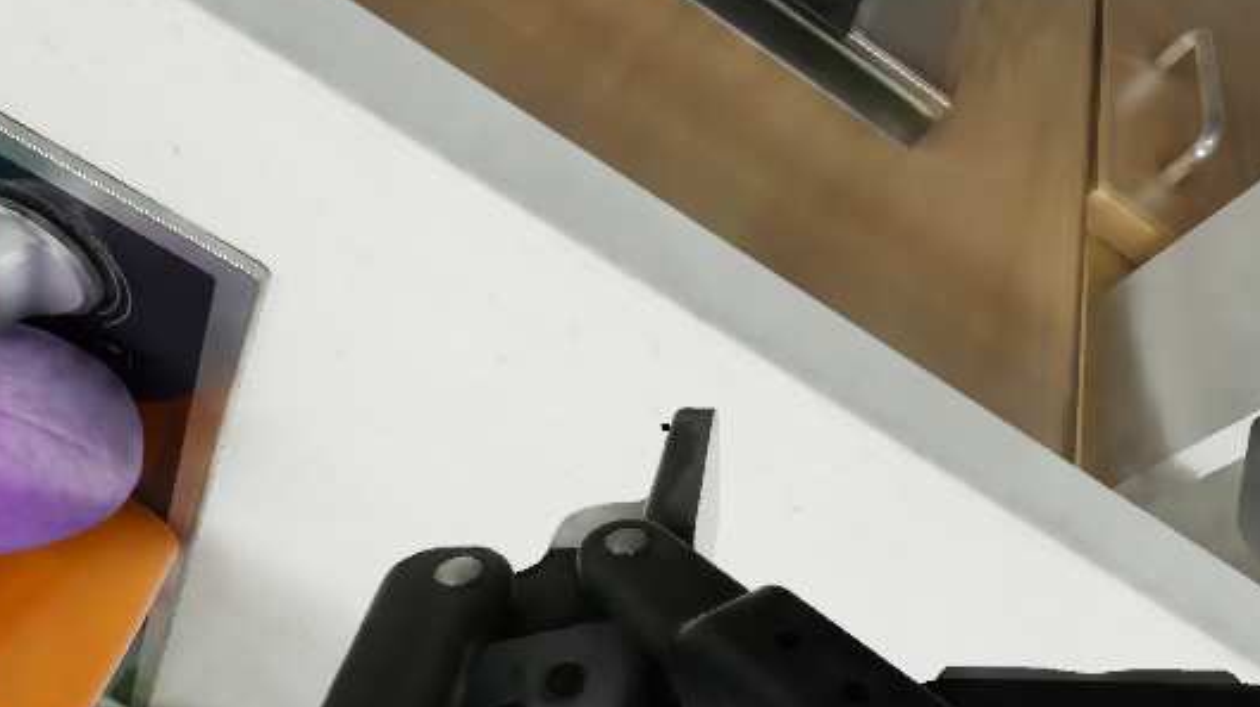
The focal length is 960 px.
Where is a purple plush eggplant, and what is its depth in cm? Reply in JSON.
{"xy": [32, 474], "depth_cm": 25.2}
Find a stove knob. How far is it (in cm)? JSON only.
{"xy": [20, 282], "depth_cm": 25.9}
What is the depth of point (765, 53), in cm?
33.1
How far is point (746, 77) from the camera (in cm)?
31.7
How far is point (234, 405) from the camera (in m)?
0.306
